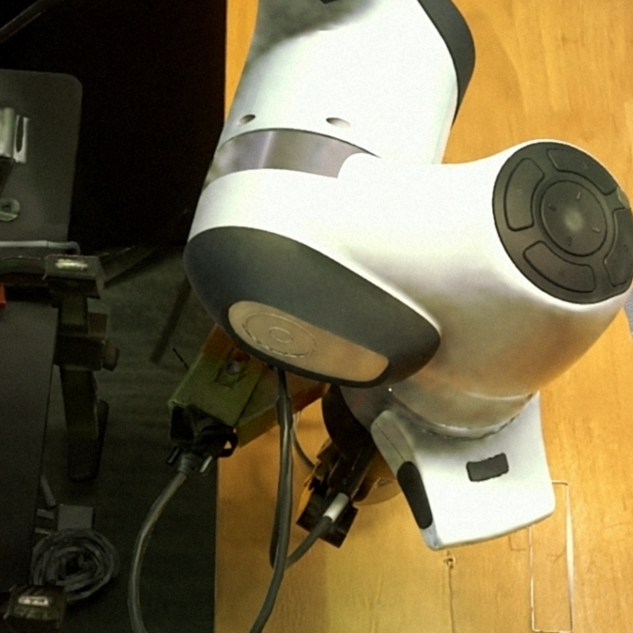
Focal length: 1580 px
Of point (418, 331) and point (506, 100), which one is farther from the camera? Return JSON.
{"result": "point (506, 100)"}
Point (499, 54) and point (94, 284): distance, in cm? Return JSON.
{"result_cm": 36.7}
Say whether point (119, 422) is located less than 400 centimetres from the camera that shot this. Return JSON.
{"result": true}
